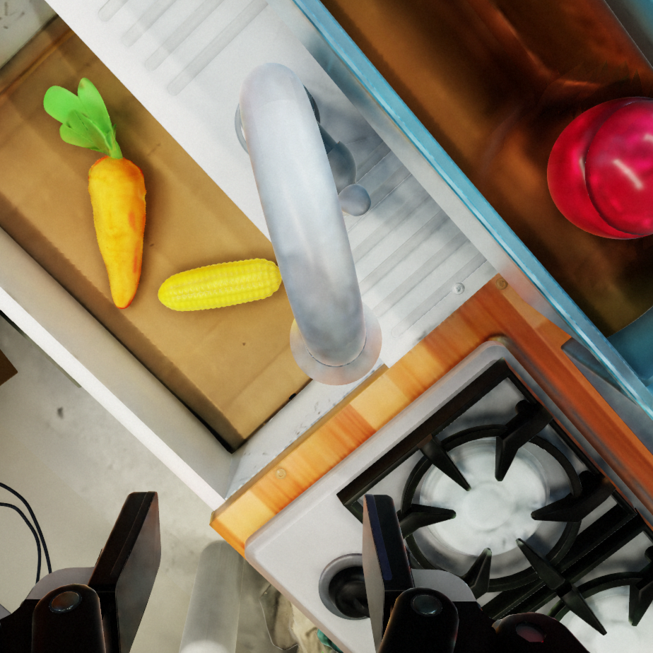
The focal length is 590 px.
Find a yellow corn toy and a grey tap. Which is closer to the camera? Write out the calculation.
Yellow corn toy: at (198, 288), depth ≈ 42.8 cm
Grey tap: at (304, 199), depth ≈ 14.4 cm
Compare the depths: 14.4 < 42.8
Closer to the camera: grey tap
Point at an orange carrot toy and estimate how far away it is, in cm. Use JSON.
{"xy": [114, 229], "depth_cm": 41.4}
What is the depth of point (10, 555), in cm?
102.0
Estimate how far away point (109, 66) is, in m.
0.34
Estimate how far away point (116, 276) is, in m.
0.43
